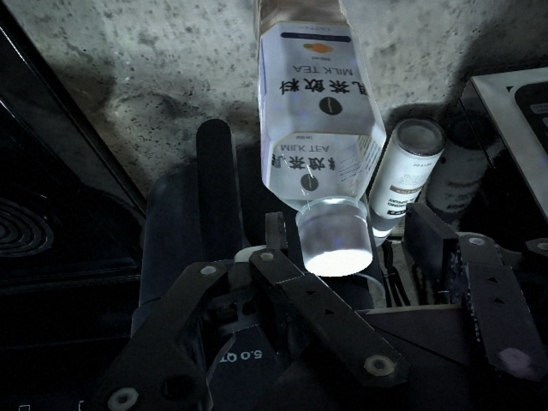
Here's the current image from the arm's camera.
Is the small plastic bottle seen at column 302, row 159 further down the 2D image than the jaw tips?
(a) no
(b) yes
a
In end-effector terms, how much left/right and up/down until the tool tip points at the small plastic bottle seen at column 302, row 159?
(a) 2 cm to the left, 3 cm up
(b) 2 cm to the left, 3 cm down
a
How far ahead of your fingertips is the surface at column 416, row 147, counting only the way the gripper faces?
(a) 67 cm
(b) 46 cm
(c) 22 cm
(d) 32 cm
c
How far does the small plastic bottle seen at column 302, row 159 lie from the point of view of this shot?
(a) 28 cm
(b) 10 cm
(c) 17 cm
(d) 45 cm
c
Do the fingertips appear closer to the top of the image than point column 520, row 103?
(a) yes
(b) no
b
